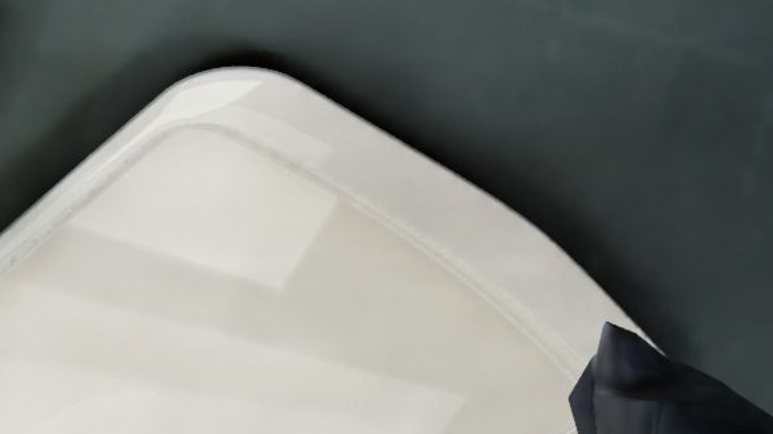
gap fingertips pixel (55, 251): 14.4 centimetres
